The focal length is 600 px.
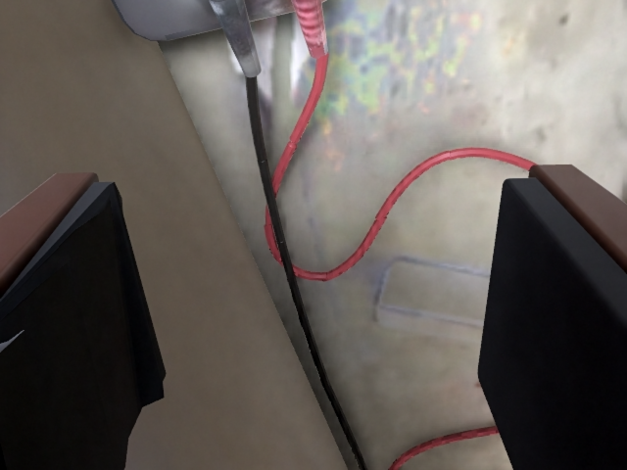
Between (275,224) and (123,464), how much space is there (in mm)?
167

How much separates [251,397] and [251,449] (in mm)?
18

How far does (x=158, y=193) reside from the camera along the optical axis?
0.550 feet

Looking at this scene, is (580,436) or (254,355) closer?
(580,436)

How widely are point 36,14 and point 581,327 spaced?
0.438 ft

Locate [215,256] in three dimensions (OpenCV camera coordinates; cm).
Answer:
(-3.2, 0.7, 19.6)

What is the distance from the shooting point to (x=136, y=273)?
6.3 centimetres

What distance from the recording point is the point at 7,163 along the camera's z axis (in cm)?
10.8

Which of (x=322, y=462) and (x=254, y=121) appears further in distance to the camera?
(x=322, y=462)

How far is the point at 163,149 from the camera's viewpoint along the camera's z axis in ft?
0.593

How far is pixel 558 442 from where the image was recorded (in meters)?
0.047

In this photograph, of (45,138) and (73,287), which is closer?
(73,287)

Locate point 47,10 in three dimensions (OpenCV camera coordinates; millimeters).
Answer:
(-61, -52, 138)

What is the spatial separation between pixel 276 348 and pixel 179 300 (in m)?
0.079

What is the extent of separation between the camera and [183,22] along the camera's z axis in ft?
0.587

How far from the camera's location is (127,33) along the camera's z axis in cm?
18.1

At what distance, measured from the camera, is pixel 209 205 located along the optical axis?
0.675 feet
